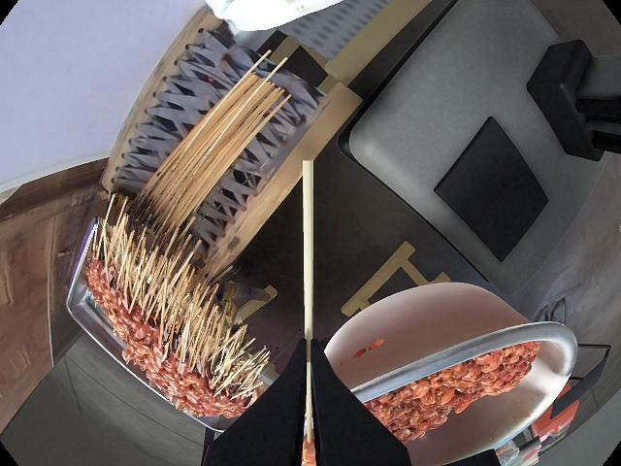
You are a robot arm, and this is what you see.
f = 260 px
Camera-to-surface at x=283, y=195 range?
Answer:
11.6 in.
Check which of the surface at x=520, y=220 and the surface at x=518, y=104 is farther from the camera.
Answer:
The surface at x=520, y=220.
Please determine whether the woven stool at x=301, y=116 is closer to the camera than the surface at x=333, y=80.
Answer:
Yes.
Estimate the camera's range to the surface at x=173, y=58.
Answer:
9.1 in.
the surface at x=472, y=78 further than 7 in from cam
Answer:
Yes.
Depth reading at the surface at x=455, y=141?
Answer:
11.9 in.
